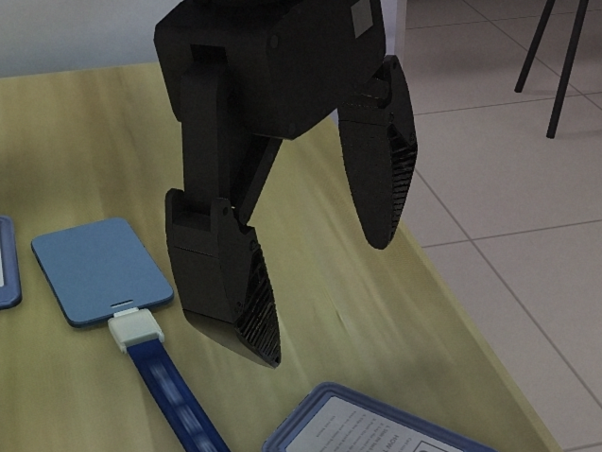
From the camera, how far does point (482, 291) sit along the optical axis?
1.880 metres

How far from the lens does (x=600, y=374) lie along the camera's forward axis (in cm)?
167.5

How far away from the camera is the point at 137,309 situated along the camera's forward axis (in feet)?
1.935

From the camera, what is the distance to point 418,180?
2252 mm

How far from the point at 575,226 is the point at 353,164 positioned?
171.2 cm

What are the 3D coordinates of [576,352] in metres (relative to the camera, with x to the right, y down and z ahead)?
(0.490, 0.224, 1.727)

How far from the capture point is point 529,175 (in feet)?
7.461

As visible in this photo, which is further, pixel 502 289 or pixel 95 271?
pixel 502 289

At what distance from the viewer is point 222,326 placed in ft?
1.241

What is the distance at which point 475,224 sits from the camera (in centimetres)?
208.8

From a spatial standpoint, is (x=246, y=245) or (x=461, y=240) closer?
(x=246, y=245)

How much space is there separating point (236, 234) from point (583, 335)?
1.515 m

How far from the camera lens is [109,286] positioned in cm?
61.1

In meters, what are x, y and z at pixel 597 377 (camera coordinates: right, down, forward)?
(0.509, 0.260, 1.669)

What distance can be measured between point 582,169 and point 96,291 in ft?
6.166

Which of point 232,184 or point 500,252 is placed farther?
point 500,252

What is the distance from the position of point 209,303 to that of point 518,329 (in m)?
1.479
